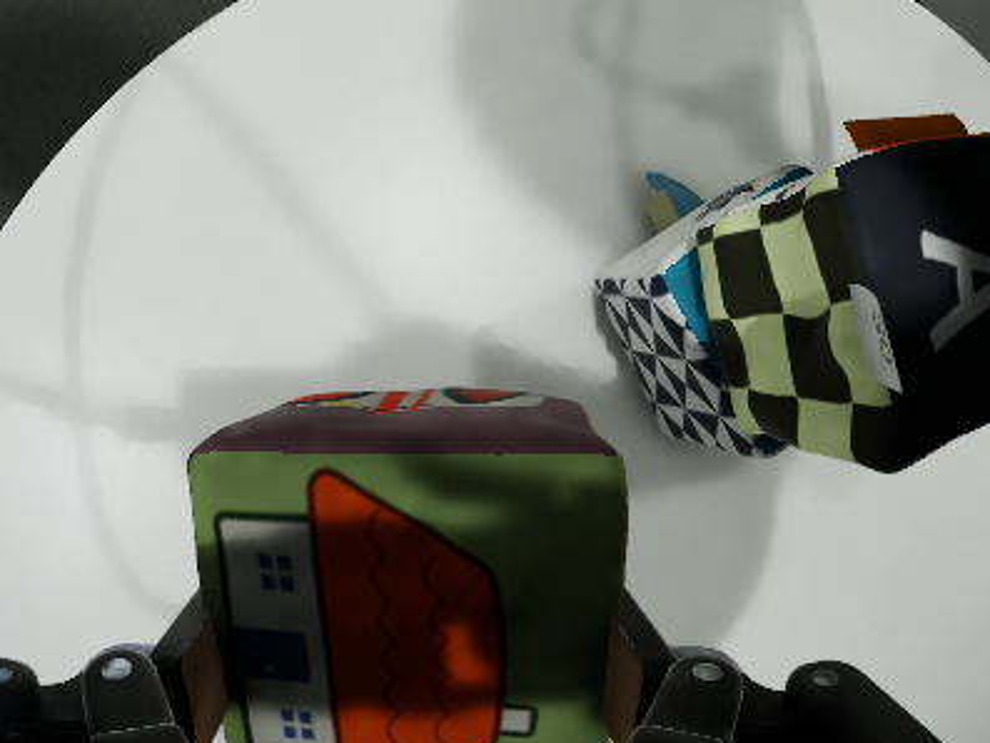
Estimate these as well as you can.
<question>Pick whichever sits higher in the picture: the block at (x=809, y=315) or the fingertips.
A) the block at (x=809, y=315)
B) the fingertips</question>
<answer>A</answer>
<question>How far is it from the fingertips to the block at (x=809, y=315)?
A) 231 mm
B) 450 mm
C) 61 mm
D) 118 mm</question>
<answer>D</answer>
